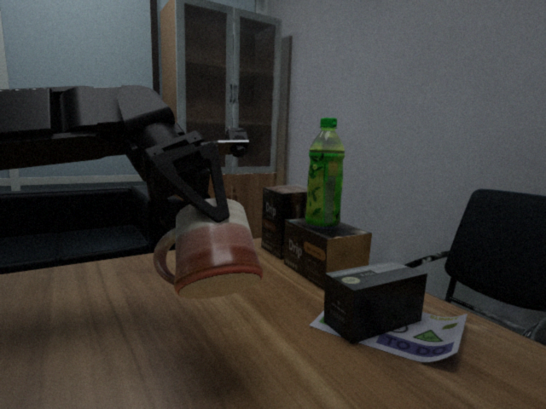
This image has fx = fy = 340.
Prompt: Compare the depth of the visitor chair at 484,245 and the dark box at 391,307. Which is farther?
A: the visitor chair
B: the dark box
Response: A

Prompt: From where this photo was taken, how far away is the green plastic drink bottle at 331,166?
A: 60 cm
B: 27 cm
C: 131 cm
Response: A

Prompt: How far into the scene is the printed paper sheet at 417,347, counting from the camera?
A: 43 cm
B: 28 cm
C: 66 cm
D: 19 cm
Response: A

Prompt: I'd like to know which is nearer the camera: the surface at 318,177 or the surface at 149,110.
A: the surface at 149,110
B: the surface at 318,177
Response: A

